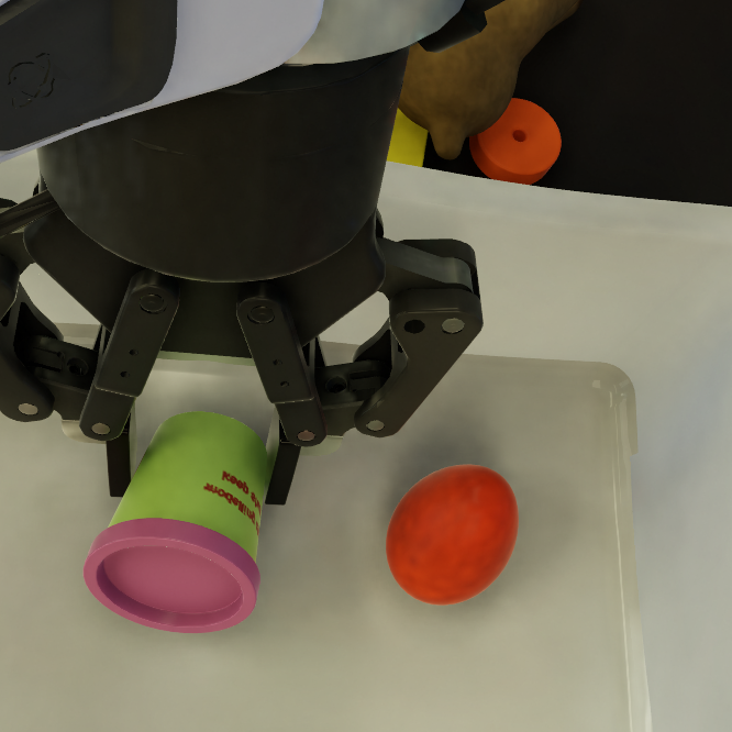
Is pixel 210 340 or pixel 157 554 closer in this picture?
pixel 210 340

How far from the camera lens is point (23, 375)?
0.264 meters

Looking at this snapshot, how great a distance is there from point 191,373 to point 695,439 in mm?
177

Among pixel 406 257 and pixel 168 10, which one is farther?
pixel 406 257

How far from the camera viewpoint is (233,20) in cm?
14.5

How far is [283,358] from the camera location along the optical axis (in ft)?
0.833

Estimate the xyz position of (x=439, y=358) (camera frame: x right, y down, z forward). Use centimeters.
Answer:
(1.9, -0.2, 26.3)

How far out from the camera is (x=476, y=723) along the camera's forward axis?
1.079 ft

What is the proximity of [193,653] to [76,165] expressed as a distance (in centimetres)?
18.5

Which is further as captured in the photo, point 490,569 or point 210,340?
point 490,569

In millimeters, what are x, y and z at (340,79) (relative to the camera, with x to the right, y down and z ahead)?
(-4, -50, 177)

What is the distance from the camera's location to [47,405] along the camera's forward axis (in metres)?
0.272

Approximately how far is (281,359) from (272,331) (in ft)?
0.037

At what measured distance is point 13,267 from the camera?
241 millimetres

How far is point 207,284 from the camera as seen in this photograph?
0.792ft

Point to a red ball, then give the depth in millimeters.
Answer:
(456,539), 302 millimeters

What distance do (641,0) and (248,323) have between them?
30.4cm

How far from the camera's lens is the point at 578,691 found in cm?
33.8
